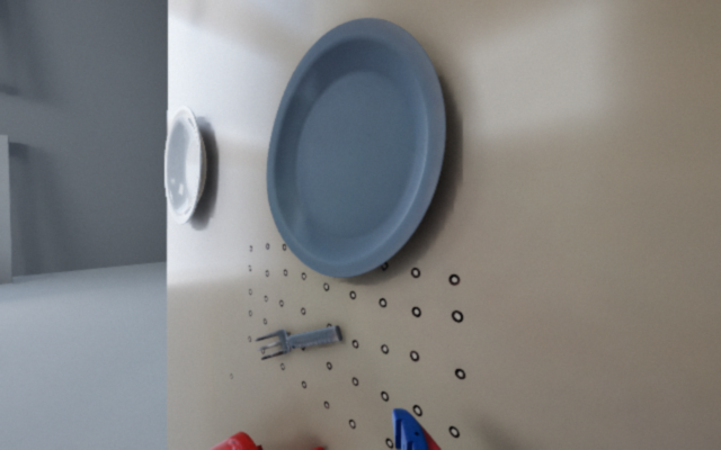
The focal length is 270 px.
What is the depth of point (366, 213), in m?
0.181
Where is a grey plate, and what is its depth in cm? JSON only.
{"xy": [326, 185], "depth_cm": 20.7}
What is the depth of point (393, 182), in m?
0.166
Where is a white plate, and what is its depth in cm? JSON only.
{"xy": [193, 169], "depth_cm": 40.9}
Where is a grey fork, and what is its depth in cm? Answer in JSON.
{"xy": [334, 334], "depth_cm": 20.1}
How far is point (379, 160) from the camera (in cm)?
17.3
